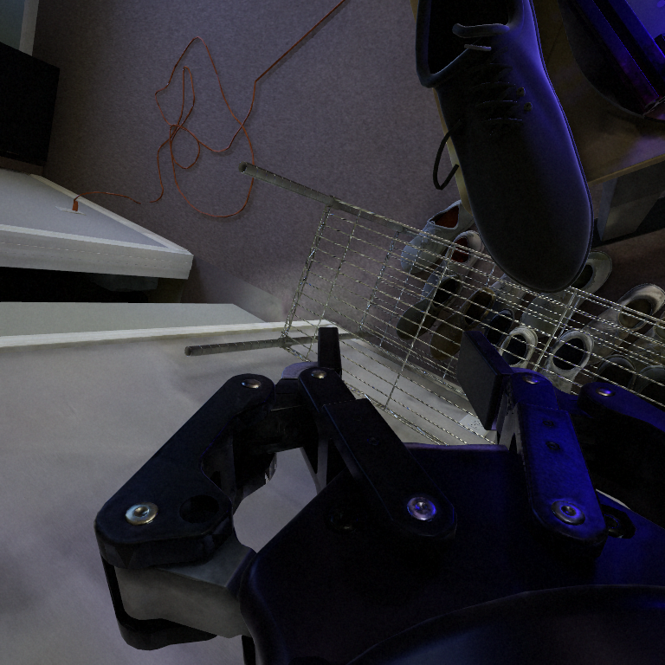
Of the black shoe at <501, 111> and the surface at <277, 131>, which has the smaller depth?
black shoe at <501, 111>
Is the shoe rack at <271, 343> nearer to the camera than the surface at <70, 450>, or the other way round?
surface at <70, 450>
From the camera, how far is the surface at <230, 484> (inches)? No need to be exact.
4
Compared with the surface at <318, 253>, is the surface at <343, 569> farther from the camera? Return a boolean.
false
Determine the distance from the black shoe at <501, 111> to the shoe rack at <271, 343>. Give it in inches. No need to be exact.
32
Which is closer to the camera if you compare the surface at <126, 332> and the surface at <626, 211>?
surface at <626, 211>
